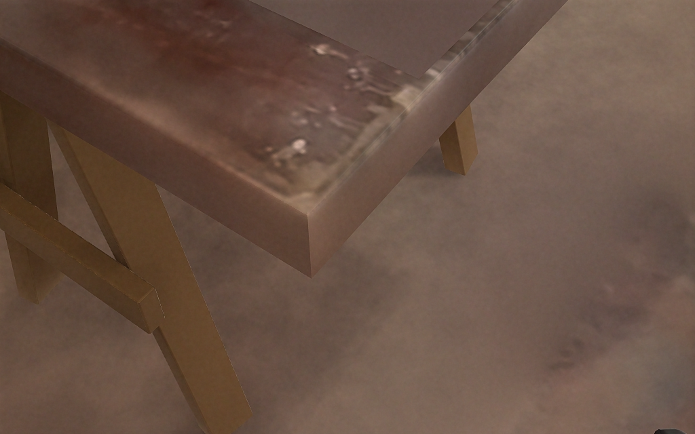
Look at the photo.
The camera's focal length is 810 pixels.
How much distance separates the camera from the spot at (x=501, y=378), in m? Estimated at 1.071 meters.
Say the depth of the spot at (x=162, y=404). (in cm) The spot at (x=162, y=404) sits about 104.1 centimeters away.
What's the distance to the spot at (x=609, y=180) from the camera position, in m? 1.305 meters, roughly.
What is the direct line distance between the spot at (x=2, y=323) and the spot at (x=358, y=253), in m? It comes to 0.506 meters.
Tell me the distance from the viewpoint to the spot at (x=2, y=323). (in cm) The depth is 111.4 centimeters.
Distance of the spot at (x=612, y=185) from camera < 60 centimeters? No.
